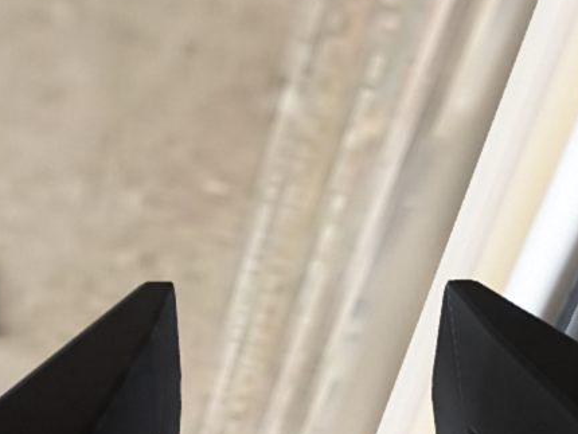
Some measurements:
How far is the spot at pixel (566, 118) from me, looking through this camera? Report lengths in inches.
4.7 in.

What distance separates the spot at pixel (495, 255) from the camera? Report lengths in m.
0.136 m.

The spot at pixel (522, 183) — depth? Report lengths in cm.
13.0 cm.

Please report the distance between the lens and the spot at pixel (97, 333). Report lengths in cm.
6.4 cm.

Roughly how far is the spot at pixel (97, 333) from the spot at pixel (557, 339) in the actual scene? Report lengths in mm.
33 mm.

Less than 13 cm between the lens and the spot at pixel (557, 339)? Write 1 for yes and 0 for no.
1

